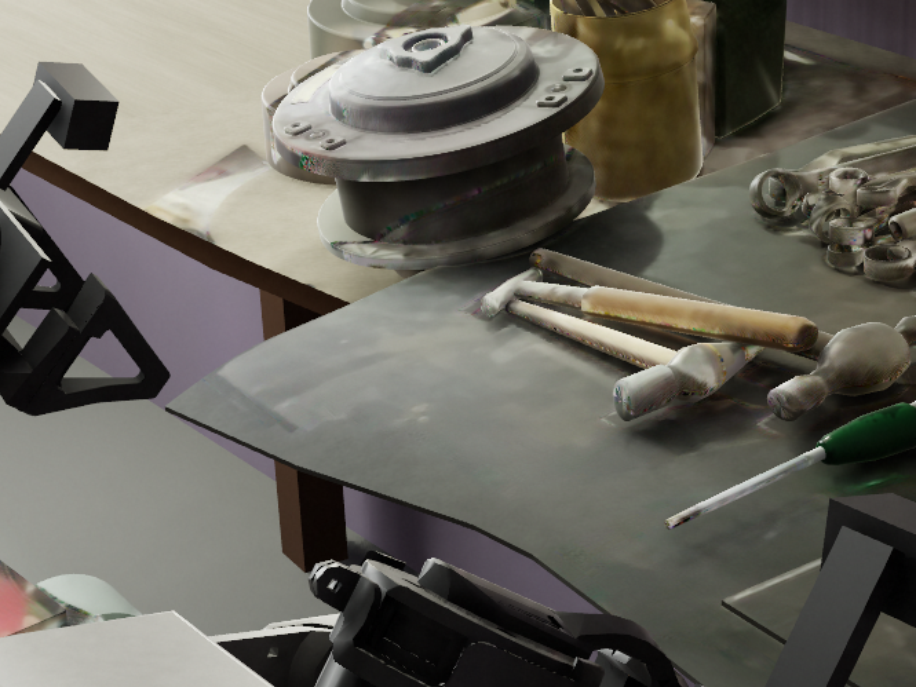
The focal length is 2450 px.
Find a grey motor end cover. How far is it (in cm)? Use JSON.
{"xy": [397, 134], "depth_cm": 147.8}
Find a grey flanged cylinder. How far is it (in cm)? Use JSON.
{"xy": [496, 242], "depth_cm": 147.9}
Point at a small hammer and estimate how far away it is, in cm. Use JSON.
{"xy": [729, 318], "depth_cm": 130.2}
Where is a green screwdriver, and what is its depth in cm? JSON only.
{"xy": [882, 444], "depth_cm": 121.2}
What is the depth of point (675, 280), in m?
1.44
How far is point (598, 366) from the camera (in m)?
1.34
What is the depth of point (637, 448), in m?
1.26
